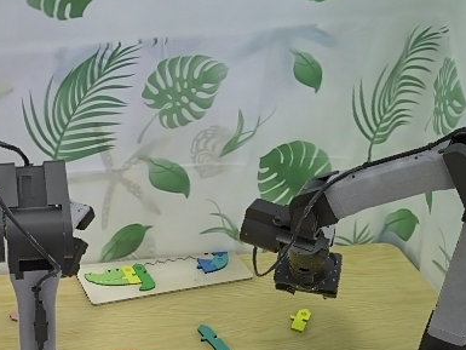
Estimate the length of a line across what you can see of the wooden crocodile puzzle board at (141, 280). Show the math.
True size ≈ 32.9 cm
Edge pixels: (81, 286), (250, 271)
Size in pixels = √((250 − 81)² + (286 − 271)²) = 170 px
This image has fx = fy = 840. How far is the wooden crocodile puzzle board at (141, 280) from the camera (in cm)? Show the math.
Distance from the camera = focal length × true size ÷ size in pixels = 840 × 32.9 ÷ 170 = 162.6 cm
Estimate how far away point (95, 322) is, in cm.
149.2
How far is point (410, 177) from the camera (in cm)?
114.7
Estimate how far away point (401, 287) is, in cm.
160.7
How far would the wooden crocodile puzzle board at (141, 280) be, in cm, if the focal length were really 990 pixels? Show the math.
Distance from the camera = focal length × true size ÷ size in pixels = 990 × 32.9 ÷ 170 = 191.6 cm
